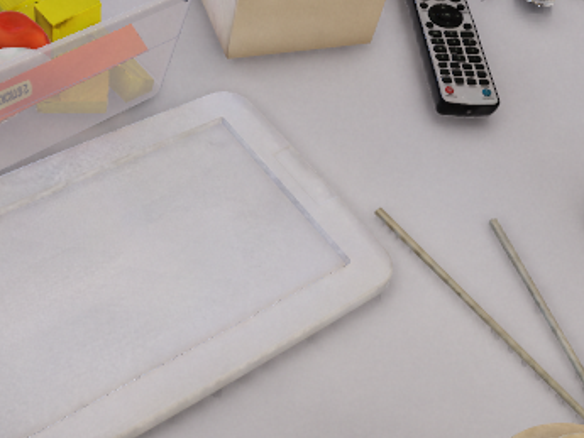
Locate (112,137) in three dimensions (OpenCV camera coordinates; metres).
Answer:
(-0.130, -0.059, 0.599)

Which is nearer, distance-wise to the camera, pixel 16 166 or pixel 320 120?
pixel 16 166

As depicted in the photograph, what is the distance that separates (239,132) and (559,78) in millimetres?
300

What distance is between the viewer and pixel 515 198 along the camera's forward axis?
2.147 ft

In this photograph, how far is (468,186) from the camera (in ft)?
2.143

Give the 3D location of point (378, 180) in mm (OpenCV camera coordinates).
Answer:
(64, -29, 640)

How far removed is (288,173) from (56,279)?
7.30 inches

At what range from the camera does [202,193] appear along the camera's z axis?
1.934 feet

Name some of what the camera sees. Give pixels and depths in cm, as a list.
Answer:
- white bin lid [149,217]: 56.8 cm

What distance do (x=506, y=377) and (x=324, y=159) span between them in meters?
0.204

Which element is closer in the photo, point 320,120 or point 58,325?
point 58,325

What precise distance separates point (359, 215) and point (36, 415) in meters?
0.270

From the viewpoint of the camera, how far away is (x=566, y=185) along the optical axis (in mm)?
673

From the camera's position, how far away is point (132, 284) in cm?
53.2

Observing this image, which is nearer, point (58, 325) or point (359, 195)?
point (58, 325)

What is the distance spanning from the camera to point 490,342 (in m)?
0.570

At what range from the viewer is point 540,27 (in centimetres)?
79.3

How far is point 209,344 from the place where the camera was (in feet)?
1.680
